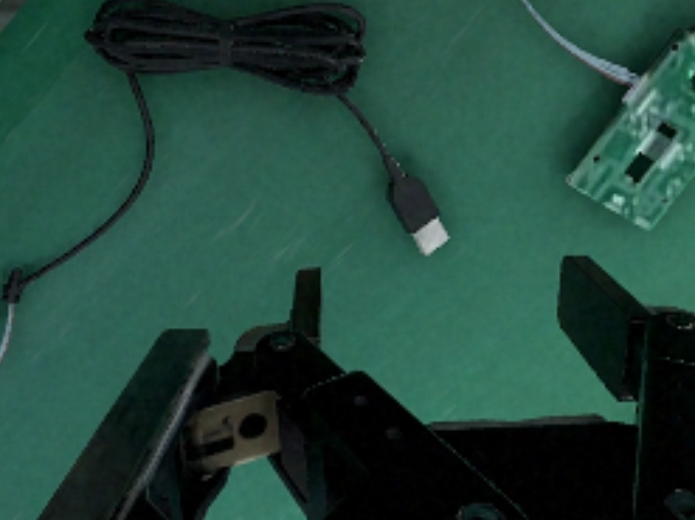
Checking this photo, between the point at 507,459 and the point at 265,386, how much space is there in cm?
4.7

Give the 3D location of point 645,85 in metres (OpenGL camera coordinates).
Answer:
(0.114, 0.068, -0.218)

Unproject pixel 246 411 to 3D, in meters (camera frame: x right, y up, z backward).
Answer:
(-0.020, -0.028, -0.114)

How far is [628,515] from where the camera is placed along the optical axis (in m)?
0.080

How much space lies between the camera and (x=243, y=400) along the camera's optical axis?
113 millimetres

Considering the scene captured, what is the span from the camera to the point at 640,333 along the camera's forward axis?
5.03 inches

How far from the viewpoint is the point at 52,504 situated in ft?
0.255

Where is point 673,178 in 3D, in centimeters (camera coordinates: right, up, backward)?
(13.2, 3.4, -23.5)

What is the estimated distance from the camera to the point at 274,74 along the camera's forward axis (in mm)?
212

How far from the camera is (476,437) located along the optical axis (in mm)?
95

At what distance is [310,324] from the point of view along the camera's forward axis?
0.424 feet

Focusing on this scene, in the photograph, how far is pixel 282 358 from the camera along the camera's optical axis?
11.3 cm

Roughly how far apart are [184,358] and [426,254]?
6.00 inches

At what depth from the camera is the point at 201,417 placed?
11.1 centimetres

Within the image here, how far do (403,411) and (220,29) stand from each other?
16.4 centimetres

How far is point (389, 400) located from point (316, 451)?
16 mm
